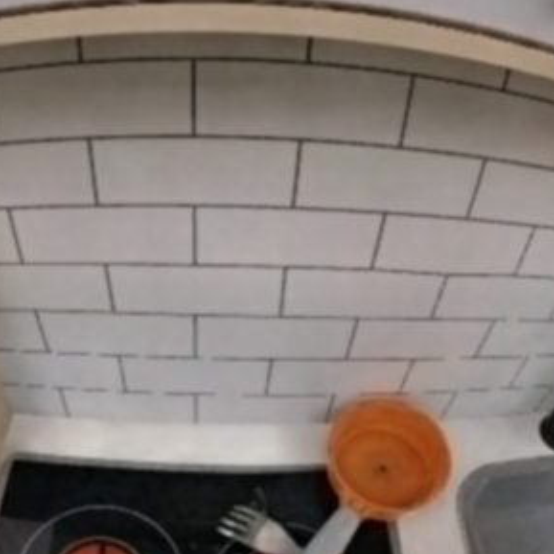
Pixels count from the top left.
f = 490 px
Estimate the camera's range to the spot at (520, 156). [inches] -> It's about 9.3 inches away.
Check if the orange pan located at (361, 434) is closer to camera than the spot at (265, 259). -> no
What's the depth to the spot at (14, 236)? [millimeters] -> Estimated at 236 millimeters.
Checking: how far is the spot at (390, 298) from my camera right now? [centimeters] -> I'd say 28.8 centimeters.
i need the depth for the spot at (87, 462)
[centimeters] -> 30.5 centimeters, roughly.
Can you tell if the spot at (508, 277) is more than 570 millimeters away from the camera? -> no
